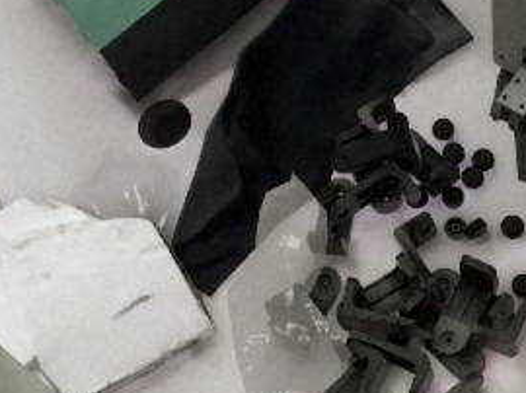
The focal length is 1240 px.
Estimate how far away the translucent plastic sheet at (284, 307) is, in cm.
122.8
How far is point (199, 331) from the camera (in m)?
1.202
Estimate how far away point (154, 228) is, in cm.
127.2
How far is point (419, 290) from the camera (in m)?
1.152
